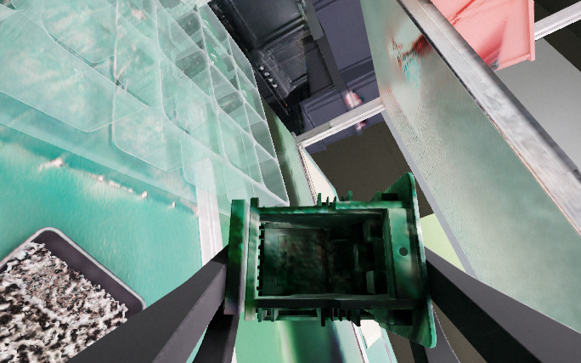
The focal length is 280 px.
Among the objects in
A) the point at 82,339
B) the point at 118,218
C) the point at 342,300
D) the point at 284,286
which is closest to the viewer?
the point at 342,300

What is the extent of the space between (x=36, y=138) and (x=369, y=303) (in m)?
0.255

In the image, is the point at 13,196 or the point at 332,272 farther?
the point at 13,196

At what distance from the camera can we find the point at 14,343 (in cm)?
14.6

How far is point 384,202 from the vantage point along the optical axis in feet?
0.284

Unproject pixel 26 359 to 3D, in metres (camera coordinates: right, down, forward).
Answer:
(-0.132, 0.090, 0.149)

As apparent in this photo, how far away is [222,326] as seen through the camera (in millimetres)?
91

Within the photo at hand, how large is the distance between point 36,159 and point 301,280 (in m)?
0.213

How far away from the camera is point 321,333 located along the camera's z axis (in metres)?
0.573

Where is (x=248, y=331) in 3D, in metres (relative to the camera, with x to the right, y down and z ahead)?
(-0.051, 0.188, 0.355)

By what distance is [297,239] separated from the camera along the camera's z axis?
11.9cm

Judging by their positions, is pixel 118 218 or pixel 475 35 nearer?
pixel 118 218

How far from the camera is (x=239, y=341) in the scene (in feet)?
1.091

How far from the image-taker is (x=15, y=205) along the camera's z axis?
0.609 feet

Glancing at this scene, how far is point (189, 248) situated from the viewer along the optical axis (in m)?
0.314

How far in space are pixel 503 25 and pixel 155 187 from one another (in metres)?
0.556
